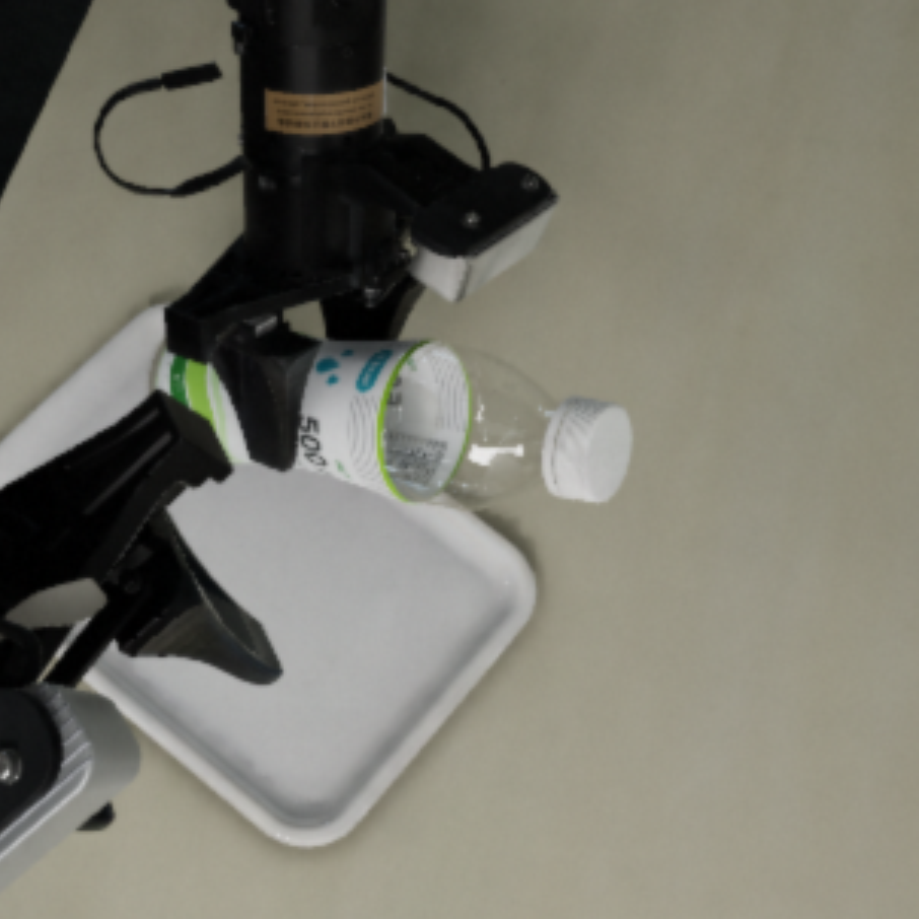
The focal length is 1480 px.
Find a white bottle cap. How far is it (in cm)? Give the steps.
Location: (591, 479)
Edges: (584, 501), (600, 402)
Size in pixels = sqrt((600 - 584)**2 + (501 - 402)**2) = 100 px
Real size ~ 3.9 cm
Depth = focal length * real size / size in pixels = 1480 * 3.9 / 100 = 57.7 cm
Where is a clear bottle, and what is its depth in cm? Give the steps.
Location: (375, 430)
Edges: (424, 501), (453, 341)
Size in pixels = sqrt((453 - 424)**2 + (501 - 341)**2) = 163 px
Real size ~ 6.7 cm
Depth = focal length * real size / size in pixels = 1480 * 6.7 / 163 = 60.8 cm
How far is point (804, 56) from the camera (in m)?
0.91
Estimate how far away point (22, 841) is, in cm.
29.2
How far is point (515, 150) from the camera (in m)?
0.86
